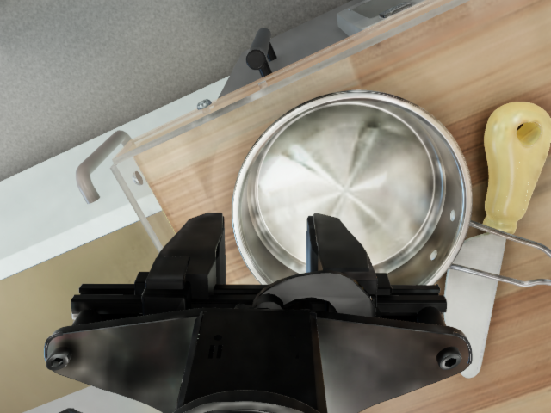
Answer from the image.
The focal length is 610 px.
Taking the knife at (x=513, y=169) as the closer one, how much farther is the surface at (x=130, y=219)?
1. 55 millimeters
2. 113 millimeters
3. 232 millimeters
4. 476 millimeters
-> 2
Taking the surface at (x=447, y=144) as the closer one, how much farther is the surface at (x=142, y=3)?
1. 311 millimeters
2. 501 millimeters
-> 2
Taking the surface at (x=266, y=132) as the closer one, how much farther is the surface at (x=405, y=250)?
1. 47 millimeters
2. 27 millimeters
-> 1
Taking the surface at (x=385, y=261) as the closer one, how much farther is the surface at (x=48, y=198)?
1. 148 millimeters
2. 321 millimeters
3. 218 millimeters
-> 3
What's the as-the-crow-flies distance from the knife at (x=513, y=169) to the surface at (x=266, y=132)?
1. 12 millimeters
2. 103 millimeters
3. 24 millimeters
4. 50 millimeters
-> 2
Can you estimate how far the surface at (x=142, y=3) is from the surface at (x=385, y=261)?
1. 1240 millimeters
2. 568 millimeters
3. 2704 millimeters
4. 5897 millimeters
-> 2
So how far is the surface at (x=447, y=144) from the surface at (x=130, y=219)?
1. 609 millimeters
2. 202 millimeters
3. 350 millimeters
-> 2
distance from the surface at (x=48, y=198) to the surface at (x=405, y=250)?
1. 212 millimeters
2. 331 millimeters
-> 2
